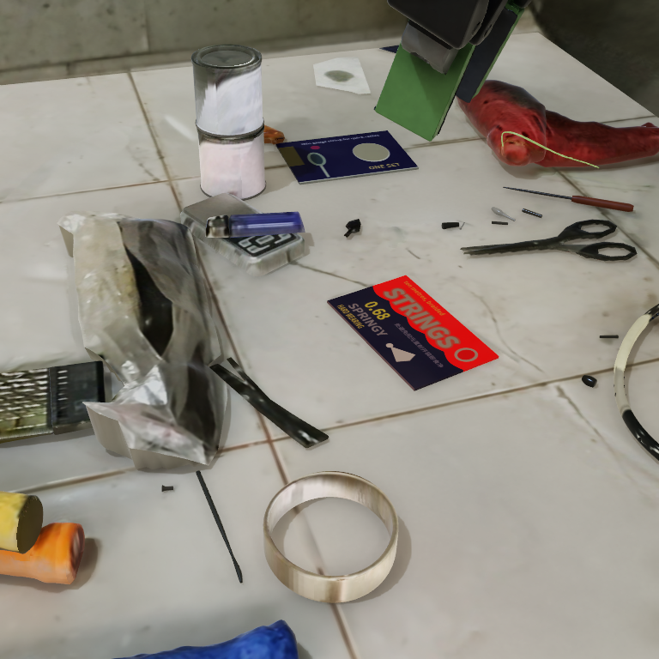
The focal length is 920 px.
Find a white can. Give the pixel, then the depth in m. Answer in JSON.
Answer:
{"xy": [238, 159], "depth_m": 0.886}

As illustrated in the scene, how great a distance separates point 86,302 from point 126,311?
0.045 meters

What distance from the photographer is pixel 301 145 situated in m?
1.009

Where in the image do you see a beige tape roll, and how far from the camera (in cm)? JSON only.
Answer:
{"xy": [284, 496], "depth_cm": 58.2}

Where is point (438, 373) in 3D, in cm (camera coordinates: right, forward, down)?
(8.3, 70.5, 3.4)

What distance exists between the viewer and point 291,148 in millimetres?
1002

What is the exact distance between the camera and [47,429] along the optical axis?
63.5cm

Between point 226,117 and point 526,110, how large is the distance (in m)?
0.321

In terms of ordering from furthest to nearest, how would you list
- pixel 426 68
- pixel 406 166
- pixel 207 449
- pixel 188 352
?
pixel 406 166 → pixel 188 352 → pixel 207 449 → pixel 426 68

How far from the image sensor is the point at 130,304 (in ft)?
2.350

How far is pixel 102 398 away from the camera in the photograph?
2.159ft

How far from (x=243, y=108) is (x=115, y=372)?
0.309 metres

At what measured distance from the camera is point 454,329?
75.0cm

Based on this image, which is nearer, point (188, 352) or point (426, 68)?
point (426, 68)

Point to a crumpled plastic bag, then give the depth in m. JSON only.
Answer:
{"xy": [160, 287], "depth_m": 0.733}

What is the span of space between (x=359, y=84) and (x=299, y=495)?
693 millimetres

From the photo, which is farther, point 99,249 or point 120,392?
point 99,249

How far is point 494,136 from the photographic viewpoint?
0.962 metres

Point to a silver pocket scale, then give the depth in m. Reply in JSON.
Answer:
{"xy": [281, 248], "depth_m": 0.818}

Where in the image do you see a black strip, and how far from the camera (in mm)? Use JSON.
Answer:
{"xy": [312, 435], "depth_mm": 648}

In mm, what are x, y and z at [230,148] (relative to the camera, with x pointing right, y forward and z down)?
(-95, 878, -173)

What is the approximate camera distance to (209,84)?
33.33 inches
